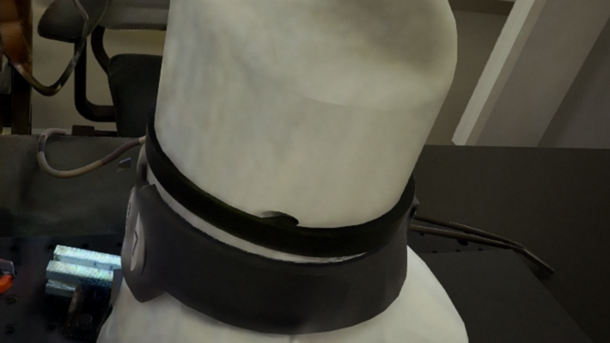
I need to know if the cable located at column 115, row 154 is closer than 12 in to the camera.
no
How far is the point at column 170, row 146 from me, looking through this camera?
8.8 in
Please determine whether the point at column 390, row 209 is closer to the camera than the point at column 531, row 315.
yes
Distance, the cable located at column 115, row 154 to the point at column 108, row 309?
6.0 in
